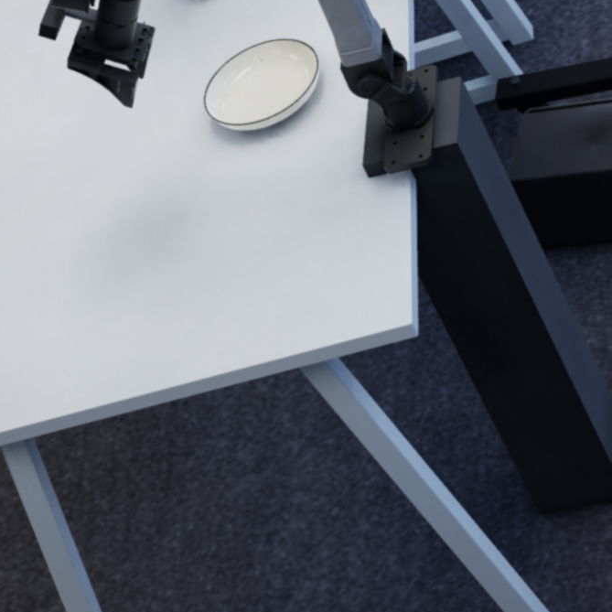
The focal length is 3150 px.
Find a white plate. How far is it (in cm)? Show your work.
Location: (249, 101)
Opposite edges: (207, 112), (317, 57)
Size in the image = √((317 − 207)² + (112 − 57)²) = 123 px
Actual size ≈ 18.0 cm
Depth = focal length × actual size / size in the image = 3150 × 18.0 / 123 = 461.0 cm
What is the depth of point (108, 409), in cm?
435.2
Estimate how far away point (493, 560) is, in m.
4.585
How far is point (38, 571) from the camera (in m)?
5.293
